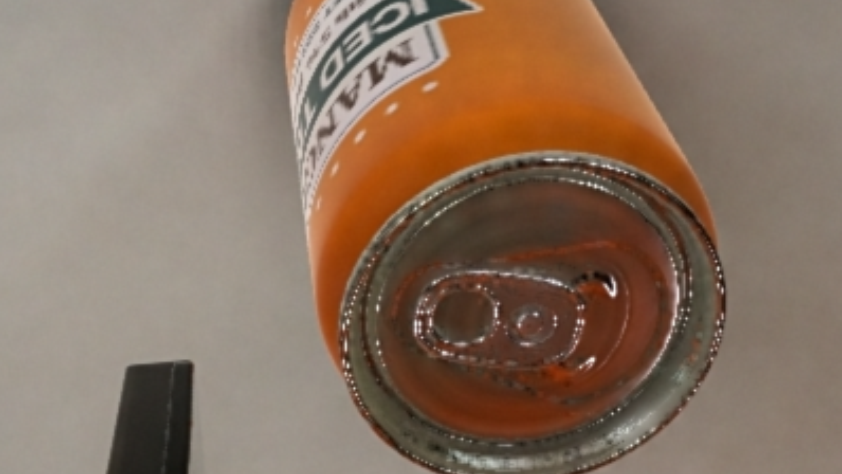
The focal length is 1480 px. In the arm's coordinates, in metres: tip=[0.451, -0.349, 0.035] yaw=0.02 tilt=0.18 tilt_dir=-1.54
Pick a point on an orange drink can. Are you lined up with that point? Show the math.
Orange drink can: pixel (455, 62)
Going straight down, the gripper lands at: (530, 247)
Gap right in the picture ~ -0.006 m
Gap up in the picture ~ 0.016 m
Picture right, in the arm's axes = (cos(yaw), sin(yaw)) = (cos(0.02), sin(0.02)) = (1.000, 0.020)
Picture up, in the arm's axes = (-sin(yaw), cos(yaw)) = (-0.020, 1.000)
Move = gap right * picture right + gap up * picture up = -0.006 * (1.000, 0.020) + 0.016 * (-0.020, 1.000) = (-0.006, 0.016) m
Goal = tip + move = (0.451, -0.349) + (-0.006, 0.016) = (0.445, -0.333) m
Length of the move = sqrt((-0.006)**2 + 0.016**2) = 0.017 m
Lined up (within 0.02 m)? 0.017 < 0.02, so yes
